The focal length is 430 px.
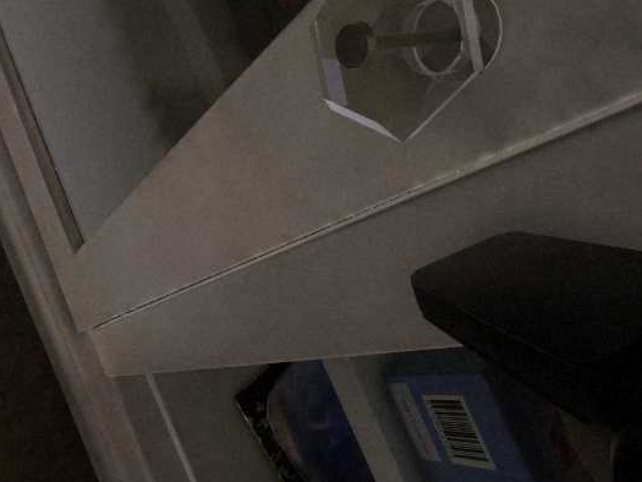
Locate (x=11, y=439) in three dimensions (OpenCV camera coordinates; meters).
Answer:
(-0.281, 0.173, 0.478)

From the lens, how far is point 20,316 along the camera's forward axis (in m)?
0.495

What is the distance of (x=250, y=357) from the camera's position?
0.222 metres

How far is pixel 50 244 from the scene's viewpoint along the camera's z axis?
0.409 m

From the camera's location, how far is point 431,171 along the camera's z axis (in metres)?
0.098

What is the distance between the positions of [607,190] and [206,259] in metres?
0.162

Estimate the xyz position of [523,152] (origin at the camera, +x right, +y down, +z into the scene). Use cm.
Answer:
(4.7, -2.1, 8.9)

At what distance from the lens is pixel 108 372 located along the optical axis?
434 millimetres

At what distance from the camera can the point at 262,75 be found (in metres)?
0.130

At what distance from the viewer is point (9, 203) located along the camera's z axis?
439mm

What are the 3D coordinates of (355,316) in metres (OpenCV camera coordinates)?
(0.014, 0.023, 0.153)

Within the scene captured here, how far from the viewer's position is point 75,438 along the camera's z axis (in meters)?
0.506

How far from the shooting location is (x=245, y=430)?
48.4cm
